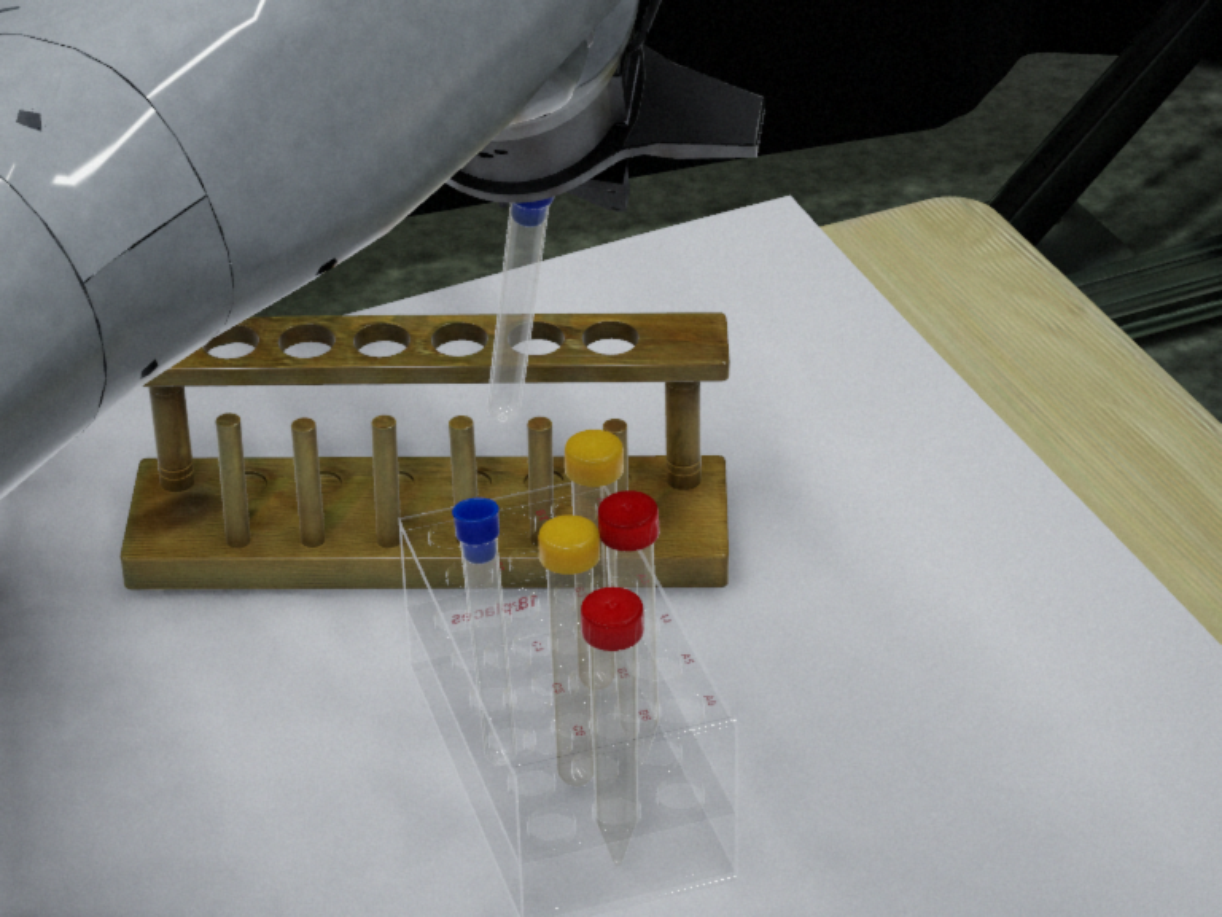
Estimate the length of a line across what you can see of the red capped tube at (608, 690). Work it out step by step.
True size ≈ 1.6 cm
Edges: (590, 690), (638, 690)
Apparent size = 638 - 590 = 48 px
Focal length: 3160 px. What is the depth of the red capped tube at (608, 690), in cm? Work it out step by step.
Distance from the camera = focal length * true size / apparent size = 3160 * 1.6 / 48 = 105.3 cm
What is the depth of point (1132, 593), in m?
1.24
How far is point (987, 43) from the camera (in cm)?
240.0
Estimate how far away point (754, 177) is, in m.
2.64
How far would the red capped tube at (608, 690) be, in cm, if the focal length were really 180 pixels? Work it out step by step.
Distance from the camera = focal length * true size / apparent size = 180 * 1.6 / 48 = 6.0 cm
